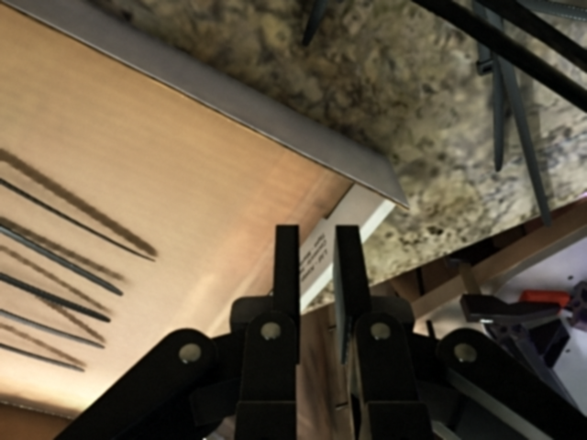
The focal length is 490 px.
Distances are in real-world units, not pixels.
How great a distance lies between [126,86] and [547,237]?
13.90 inches

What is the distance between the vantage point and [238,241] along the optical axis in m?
0.270

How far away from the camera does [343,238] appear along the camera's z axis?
0.146 m

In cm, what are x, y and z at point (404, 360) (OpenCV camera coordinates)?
(2.5, 3.1, 10.9)

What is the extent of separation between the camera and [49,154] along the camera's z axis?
232 millimetres

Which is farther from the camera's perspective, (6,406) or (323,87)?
(6,406)

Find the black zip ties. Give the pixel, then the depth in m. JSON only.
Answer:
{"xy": [500, 71], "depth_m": 0.208}

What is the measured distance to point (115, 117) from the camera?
8.69 inches

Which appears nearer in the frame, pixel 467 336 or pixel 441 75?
pixel 467 336

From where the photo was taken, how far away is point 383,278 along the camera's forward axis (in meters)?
0.296

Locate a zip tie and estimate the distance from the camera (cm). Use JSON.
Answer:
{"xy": [35, 290], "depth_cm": 27.9}

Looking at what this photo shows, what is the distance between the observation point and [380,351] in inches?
4.36

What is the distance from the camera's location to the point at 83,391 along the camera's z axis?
0.364 metres

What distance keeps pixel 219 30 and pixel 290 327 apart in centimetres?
13.5

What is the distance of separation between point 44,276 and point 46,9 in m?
0.171

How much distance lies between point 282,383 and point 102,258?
20.2 centimetres

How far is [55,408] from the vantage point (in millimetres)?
378

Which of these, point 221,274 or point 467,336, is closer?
point 467,336

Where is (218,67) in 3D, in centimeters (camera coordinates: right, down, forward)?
(-3.2, -6.5, 20.8)
